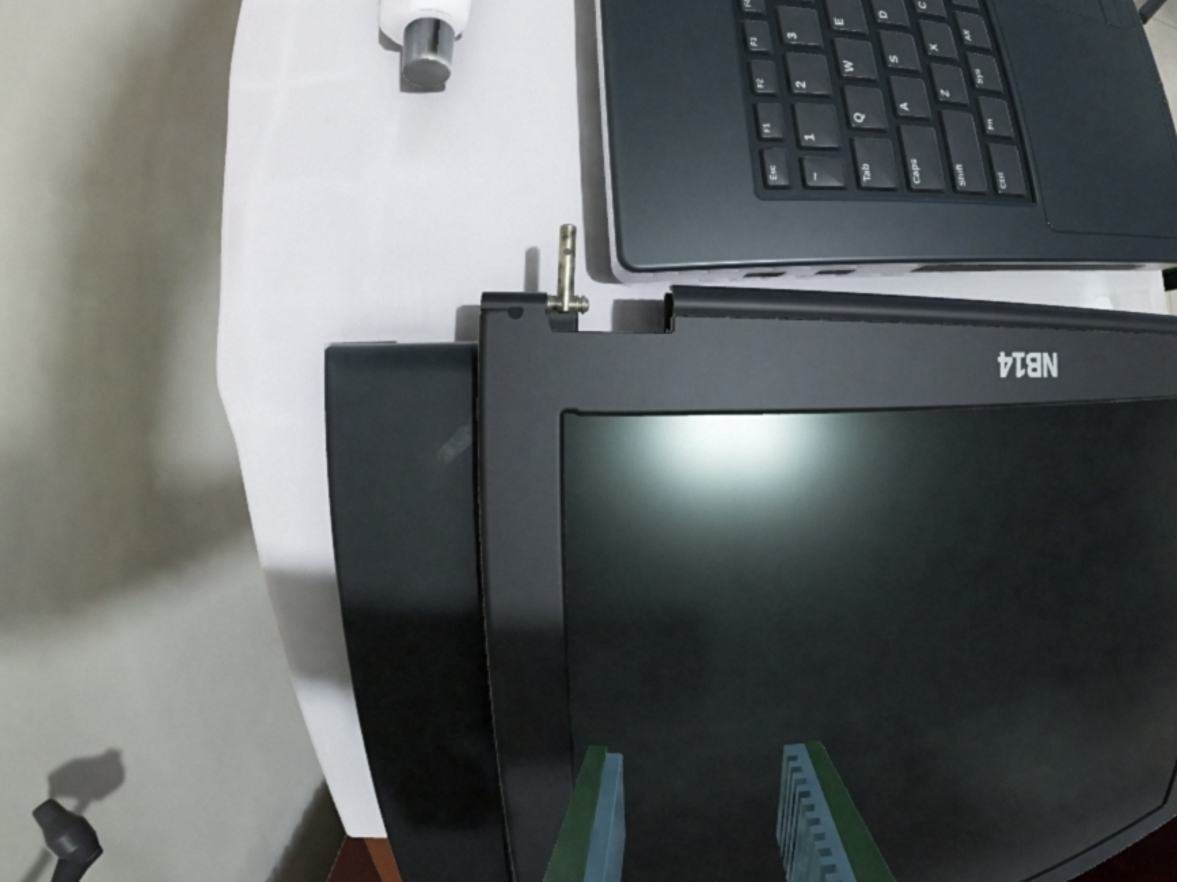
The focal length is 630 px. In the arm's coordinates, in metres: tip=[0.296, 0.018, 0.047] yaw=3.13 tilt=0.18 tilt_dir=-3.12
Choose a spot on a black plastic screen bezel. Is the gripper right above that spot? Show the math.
Black plastic screen bezel: at (725, 339)
Spot straight below the gripper: (658, 679)
Error right in the picture ~ 0.018 m
Error up in the picture ~ 0.093 m
Picture right, in the arm's axes = (cos(yaw), sin(yaw)) = (cos(3.13), sin(3.13)) = (-1.000, 0.012)
Picture up, in the arm's axes = (-sin(yaw), cos(yaw)) = (-0.012, -1.000)
Move = error right * picture right + error up * picture up = 0.018 * (-1.000, 0.012) + 0.093 * (-0.012, -1.000) = (-0.019, -0.093) m
New position = tip + move = (0.296, 0.018) + (-0.019, -0.093) = (0.277, -0.075) m
Length of the move = sqrt((-0.019)**2 + (-0.093)**2) = 0.095 m
Lined up (within 0.02 m)? 0.095 >= 0.02, so no
